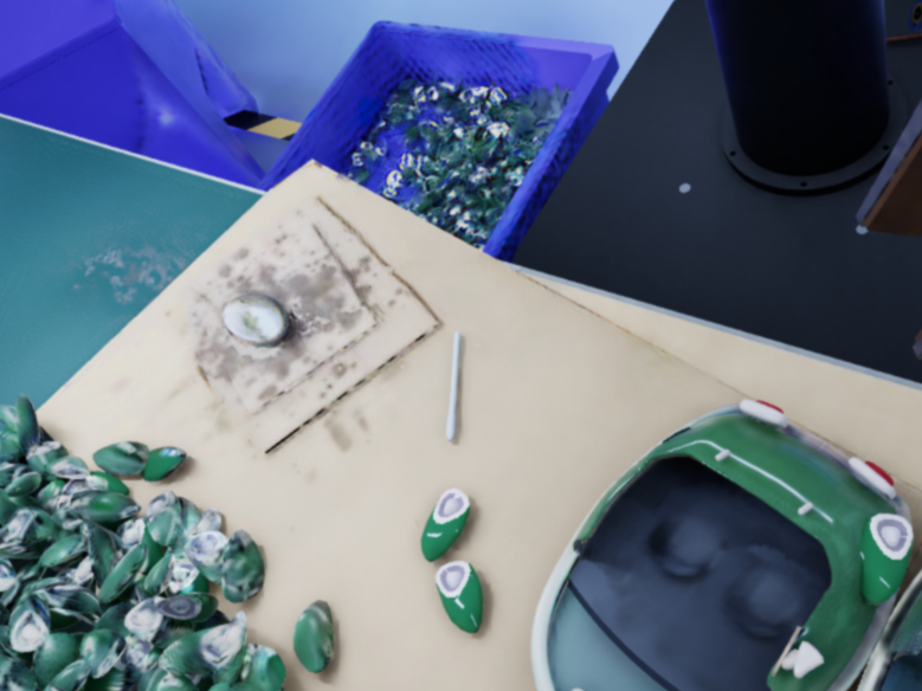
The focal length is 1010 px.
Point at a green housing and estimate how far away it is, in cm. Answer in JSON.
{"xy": [763, 595], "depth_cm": 45.0}
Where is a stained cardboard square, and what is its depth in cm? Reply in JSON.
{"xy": [374, 282], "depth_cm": 65.4}
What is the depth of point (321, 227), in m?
0.696
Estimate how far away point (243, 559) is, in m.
0.556
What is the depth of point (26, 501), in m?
0.610
